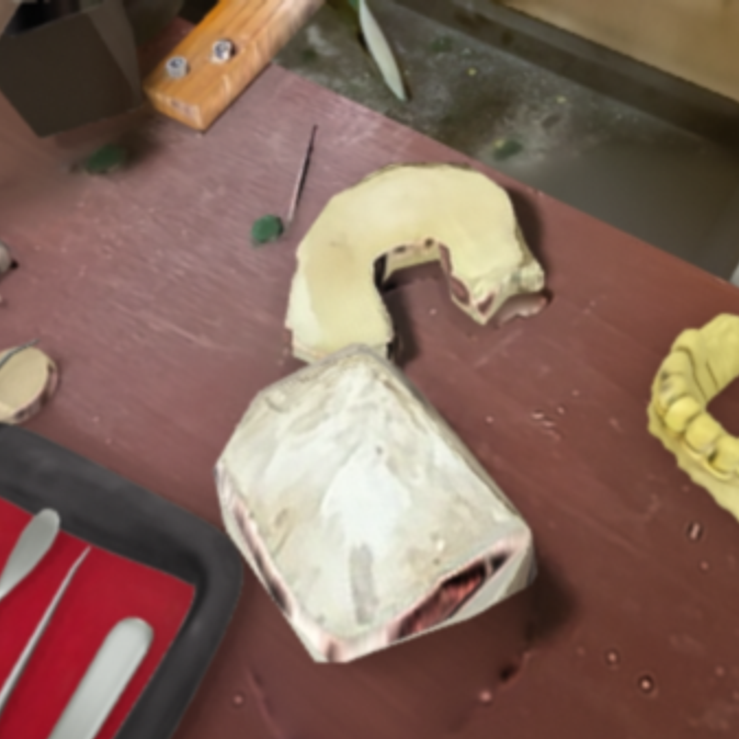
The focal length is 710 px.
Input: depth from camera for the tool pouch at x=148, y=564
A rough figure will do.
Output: approximately 17 cm
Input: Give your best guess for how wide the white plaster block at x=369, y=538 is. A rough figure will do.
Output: approximately 5 cm
